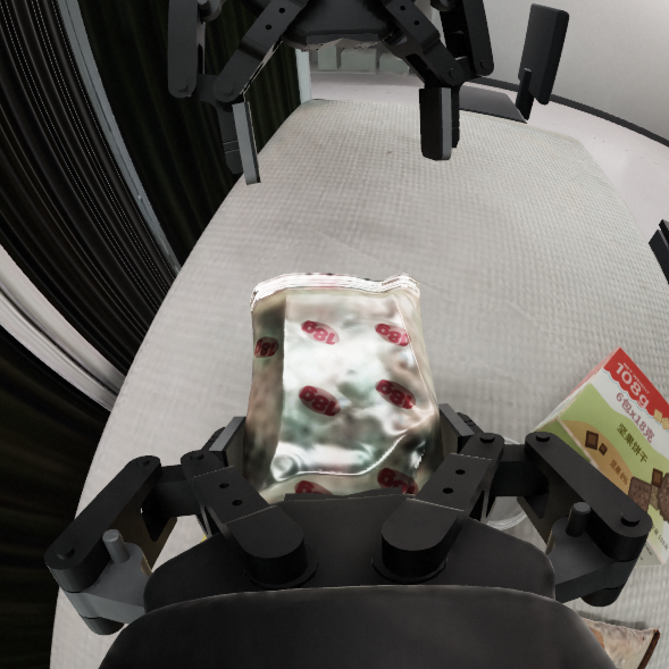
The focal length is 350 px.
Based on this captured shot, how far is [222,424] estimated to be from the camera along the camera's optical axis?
0.254m

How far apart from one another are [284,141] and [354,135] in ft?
0.373

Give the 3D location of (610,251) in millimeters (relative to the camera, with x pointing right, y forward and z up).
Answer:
(354, 337, 104)

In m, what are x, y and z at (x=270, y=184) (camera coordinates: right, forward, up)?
(-0.085, 0.423, 0.197)

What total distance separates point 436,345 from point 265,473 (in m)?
0.202

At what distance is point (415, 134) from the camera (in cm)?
49.2

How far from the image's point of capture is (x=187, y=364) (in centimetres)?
28.4

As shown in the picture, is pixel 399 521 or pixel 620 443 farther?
pixel 620 443

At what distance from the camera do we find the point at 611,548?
0.155 ft

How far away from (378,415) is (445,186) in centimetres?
38.0

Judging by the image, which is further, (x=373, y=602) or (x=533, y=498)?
(x=533, y=498)

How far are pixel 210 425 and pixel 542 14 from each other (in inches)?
66.09

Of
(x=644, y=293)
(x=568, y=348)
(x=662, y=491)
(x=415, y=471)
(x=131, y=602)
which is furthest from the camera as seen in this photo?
(x=644, y=293)

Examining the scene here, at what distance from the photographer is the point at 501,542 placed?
5.7cm

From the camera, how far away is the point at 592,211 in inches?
15.01

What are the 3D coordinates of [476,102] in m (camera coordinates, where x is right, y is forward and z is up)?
(0.592, 1.145, 0.973)

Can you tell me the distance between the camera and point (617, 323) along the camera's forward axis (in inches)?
11.06

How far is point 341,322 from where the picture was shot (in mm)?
147

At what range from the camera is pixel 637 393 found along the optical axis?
19.0 centimetres

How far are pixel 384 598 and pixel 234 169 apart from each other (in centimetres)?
15.5

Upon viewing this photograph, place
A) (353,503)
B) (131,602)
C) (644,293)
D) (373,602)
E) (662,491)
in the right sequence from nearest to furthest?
(373,602) → (131,602) → (353,503) → (662,491) → (644,293)

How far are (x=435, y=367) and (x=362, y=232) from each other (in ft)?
0.562

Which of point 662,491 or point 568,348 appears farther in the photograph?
point 568,348
